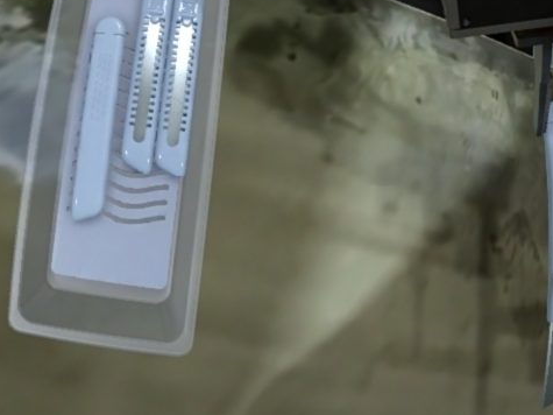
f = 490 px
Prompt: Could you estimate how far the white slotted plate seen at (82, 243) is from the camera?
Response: about 34.2 centimeters

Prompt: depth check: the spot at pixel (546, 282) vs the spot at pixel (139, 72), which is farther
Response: the spot at pixel (546, 282)

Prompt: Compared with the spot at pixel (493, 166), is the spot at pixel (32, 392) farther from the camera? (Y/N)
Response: N

